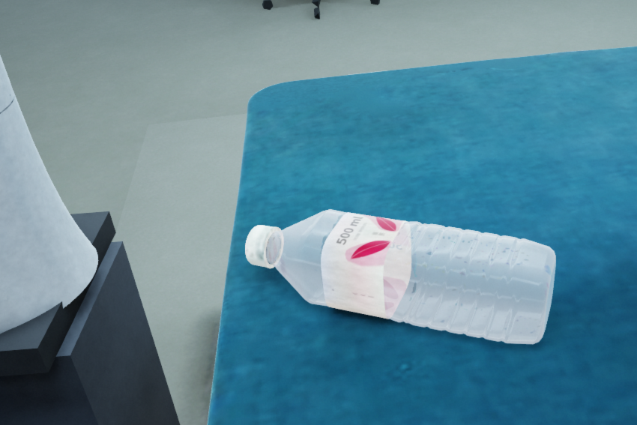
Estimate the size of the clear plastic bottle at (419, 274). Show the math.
Actual size ~ 20.3 cm
Endpoints: (266, 250), (552, 296)
Size in the image = sqrt((552 - 266)**2 + (296 - 250)**2) = 290 px
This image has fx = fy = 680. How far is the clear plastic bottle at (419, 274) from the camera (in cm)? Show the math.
Depth = focal length * actual size / size in the image = 680 * 20.3 / 290 = 47.6 cm
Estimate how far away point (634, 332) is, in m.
0.458
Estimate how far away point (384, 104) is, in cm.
80.3
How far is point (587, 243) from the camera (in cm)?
54.6
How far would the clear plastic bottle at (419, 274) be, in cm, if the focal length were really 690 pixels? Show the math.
Depth = focal length * actual size / size in the image = 690 * 20.3 / 290 = 48.3 cm
